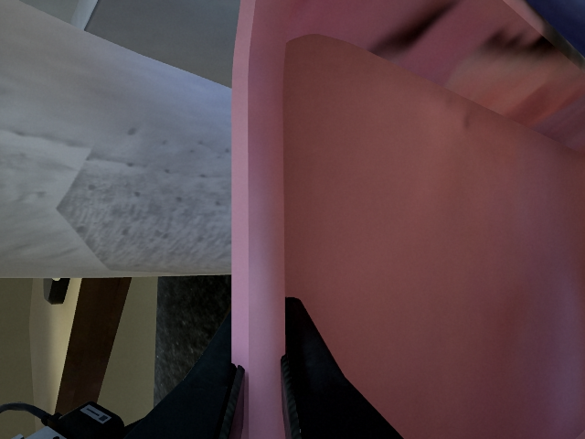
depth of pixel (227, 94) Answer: 364 mm or so.
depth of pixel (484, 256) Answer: 198 mm or so.
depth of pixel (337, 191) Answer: 135 mm or so.
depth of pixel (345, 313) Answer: 133 mm or so.
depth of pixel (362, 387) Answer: 136 mm or so.
